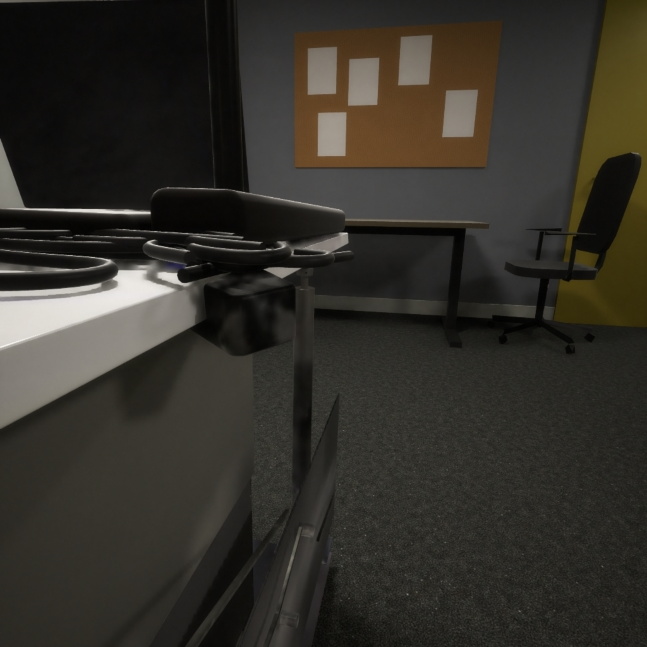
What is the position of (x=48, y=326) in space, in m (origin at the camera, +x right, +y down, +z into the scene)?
(-0.091, 0.001, 0.136)

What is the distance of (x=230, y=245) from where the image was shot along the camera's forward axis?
0.23 metres

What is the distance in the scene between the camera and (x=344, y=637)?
783 mm

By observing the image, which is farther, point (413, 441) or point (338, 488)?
point (413, 441)

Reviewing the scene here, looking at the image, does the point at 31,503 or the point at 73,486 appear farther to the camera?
the point at 73,486

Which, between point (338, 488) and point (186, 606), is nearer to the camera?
point (186, 606)

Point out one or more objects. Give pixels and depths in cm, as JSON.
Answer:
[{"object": "power brick", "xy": [234, 301], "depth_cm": 20.8}]

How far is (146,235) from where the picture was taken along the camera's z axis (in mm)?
263

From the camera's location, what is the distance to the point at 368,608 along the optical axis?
2.761ft

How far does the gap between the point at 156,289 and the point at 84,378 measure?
6.5 centimetres

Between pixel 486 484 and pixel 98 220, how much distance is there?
1275 millimetres

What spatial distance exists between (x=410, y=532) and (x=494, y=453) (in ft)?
1.66

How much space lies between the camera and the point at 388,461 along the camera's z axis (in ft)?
4.39

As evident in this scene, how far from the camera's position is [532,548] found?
1001mm

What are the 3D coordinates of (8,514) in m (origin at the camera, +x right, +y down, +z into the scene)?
(-0.144, 0.087, 0.188)

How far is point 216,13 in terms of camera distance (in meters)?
0.33

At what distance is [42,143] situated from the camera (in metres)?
0.51

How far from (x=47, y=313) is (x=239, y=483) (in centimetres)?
37.6
